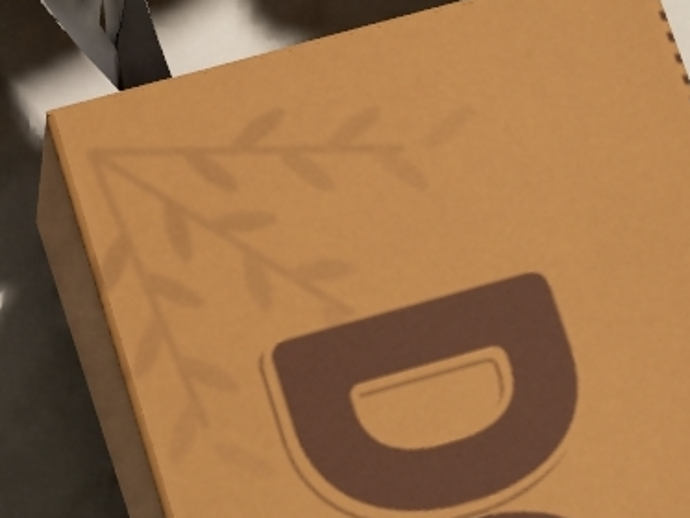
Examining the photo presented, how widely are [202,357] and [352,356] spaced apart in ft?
0.07

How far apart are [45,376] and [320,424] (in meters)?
0.07

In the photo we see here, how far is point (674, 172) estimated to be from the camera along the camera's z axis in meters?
0.68

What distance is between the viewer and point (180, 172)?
67.7 cm

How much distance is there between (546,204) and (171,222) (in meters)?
0.06

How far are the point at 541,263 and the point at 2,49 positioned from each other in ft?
0.38

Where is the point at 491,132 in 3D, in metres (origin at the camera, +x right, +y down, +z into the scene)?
(0.022, -0.019, 0.680)

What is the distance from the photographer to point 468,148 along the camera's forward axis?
2.227ft

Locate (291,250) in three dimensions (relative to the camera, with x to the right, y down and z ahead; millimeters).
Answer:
(-8, -1, 673)

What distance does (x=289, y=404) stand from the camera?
0.66 m

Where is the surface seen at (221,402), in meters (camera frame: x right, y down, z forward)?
(-0.018, 0.021, 0.664)

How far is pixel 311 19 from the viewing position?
745mm

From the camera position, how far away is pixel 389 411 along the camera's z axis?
66.3 cm

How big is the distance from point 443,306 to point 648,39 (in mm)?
53

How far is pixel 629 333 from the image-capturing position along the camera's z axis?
2.190 feet

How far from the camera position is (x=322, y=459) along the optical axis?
66.1 cm

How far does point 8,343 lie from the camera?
0.72 m

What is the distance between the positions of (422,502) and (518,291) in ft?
0.12
